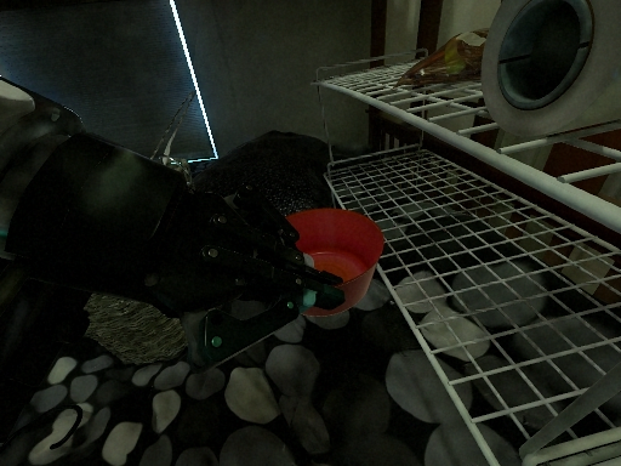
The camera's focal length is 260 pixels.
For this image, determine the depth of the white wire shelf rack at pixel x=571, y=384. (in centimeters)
19.6 cm

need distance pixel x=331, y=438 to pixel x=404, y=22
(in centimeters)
154.5 cm

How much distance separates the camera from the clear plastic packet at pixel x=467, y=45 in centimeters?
20.3 cm

